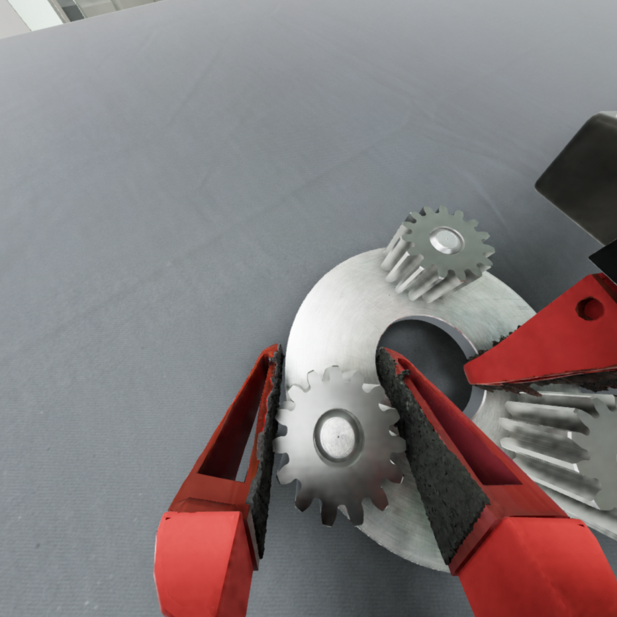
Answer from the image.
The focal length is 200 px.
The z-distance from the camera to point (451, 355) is 12.7 cm.
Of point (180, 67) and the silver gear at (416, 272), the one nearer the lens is the silver gear at (416, 272).
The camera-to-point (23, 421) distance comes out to 11.1 cm.
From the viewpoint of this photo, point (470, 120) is 20.6 cm away.
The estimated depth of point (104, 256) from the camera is 14.4 cm.
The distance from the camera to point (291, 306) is 13.5 cm.
